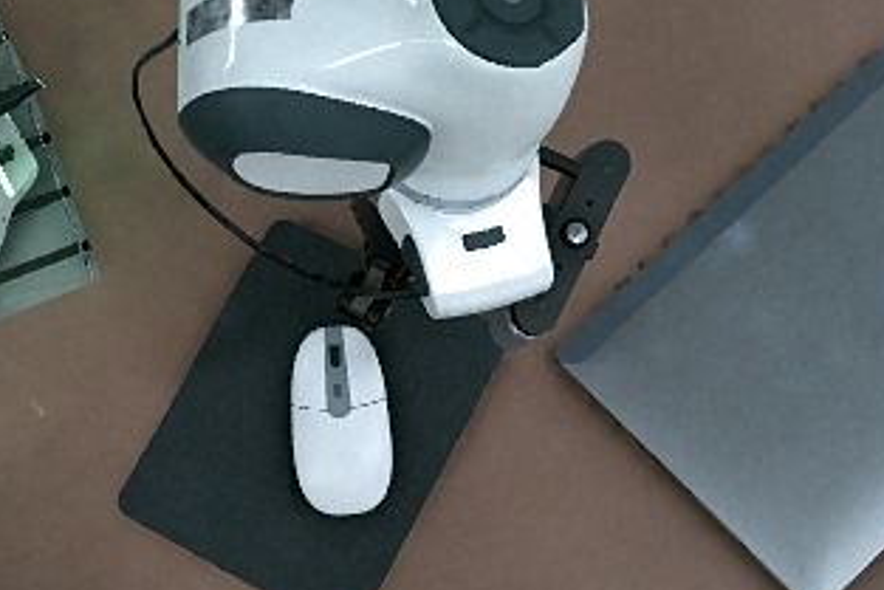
How far off is the white computer mouse at pixel (348, 399) from whoever took this picture? Roughly is fine. 103 centimeters
Hey, how wide's the white computer mouse at pixel (348, 399)? Roughly is fine. 6 centimeters
How long would the white computer mouse at pixel (348, 399) be if I held it up to a ruler? Roughly is fine. 11 centimeters
Could you estimate how far the silver laptop at pixel (732, 328) is from the camera? Roughly is fine. 104 centimeters
How much distance lies between the white computer mouse at pixel (348, 399) and the silver laptop at pixel (732, 328), point to point? Roughly is fine. 23 centimeters
